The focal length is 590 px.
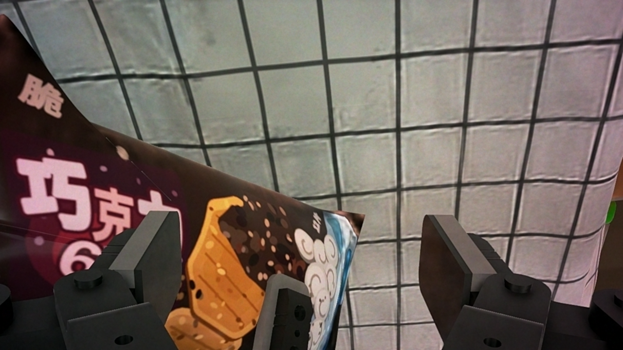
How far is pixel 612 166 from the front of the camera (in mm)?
352

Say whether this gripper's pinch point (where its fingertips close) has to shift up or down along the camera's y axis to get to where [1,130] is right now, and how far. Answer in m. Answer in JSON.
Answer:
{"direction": "up", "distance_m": 0.034}

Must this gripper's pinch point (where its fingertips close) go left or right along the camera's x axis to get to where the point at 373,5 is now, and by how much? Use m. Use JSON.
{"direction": "right", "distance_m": 0.033}

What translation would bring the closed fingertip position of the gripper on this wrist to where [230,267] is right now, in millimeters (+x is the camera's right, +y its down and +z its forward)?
(-29, 17, 72)

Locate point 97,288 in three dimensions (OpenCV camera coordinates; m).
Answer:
(-0.039, 0.021, 0.106)

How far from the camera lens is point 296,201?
28.5 centimetres

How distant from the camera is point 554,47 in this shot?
0.302m

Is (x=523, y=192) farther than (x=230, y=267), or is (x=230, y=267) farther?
(x=523, y=192)

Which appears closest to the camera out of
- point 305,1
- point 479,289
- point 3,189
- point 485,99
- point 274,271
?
point 479,289

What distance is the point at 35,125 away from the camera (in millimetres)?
199

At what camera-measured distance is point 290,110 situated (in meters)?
0.329

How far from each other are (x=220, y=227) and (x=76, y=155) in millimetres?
59

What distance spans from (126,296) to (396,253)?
1.050ft

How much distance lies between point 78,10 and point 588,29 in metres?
0.257

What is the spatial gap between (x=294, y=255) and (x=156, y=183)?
0.069 m

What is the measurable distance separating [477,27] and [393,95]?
0.056 meters

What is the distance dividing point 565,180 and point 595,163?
0.020m

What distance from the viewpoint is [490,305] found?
10.4 cm

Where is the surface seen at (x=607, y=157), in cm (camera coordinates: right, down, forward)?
(17.5, -1.0, 34.6)

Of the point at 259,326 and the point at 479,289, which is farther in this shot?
the point at 259,326

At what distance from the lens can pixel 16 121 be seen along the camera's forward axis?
0.196 meters

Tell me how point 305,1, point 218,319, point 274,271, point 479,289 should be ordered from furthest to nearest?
1. point 305,1
2. point 274,271
3. point 218,319
4. point 479,289

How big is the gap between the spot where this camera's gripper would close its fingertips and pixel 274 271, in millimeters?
90

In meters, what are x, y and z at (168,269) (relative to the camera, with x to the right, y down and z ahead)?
(-0.034, 0.023, 0.140)

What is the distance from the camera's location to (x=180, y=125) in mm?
335

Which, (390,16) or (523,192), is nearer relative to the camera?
(390,16)

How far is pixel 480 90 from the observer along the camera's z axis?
32.0 centimetres
